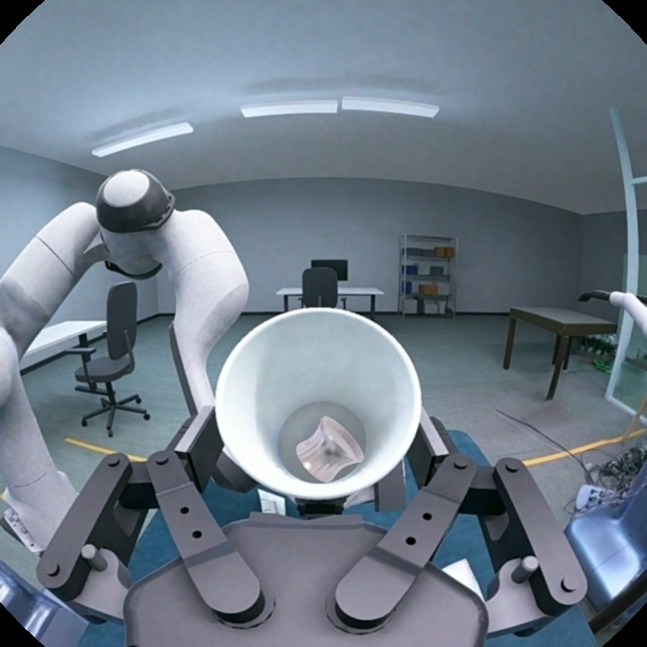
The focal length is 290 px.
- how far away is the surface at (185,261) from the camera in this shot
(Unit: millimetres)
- 366 millimetres
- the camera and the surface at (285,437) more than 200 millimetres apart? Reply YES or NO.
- NO
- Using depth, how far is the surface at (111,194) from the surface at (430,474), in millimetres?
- 433 millimetres
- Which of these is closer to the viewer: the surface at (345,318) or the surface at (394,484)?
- the surface at (345,318)
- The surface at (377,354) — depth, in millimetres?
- 123 millimetres
